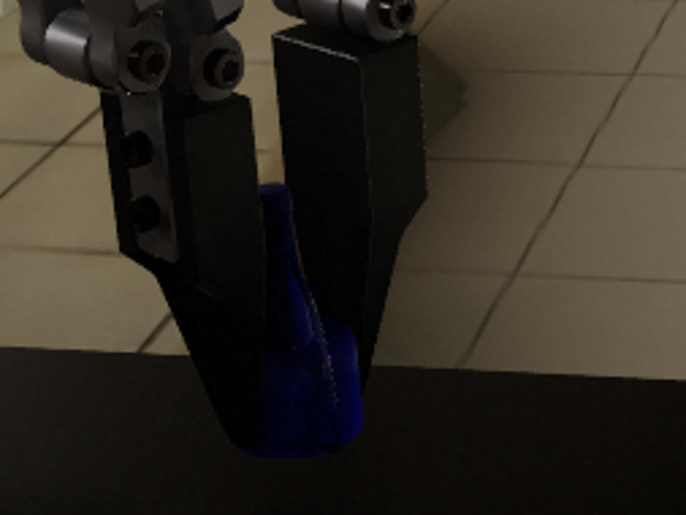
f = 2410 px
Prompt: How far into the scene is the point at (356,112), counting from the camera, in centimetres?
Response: roughly 36.3 cm

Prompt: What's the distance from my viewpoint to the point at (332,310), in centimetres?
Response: roughly 38.4 cm

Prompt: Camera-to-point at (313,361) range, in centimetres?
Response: roughly 37.0 cm

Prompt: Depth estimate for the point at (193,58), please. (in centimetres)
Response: roughly 33.7 cm

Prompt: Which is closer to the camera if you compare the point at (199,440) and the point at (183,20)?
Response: the point at (183,20)

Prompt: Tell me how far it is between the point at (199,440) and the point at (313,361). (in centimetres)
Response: roughly 4.6 cm

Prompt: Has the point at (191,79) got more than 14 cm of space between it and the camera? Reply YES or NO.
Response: YES

